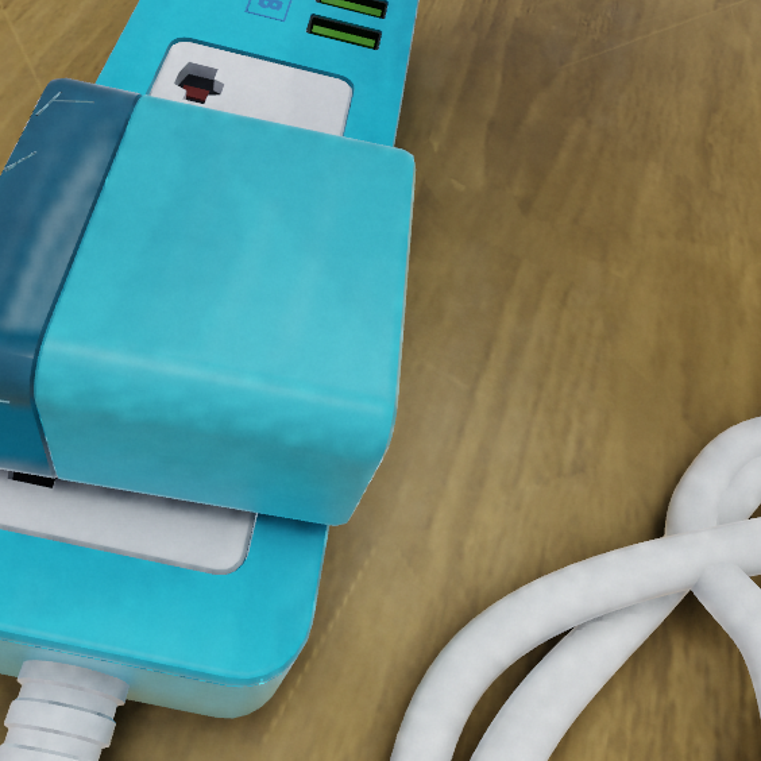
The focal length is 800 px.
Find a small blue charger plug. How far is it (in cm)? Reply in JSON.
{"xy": [184, 351], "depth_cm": 7.0}
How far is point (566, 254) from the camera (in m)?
0.165
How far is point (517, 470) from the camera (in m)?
0.135
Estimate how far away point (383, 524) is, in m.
0.125
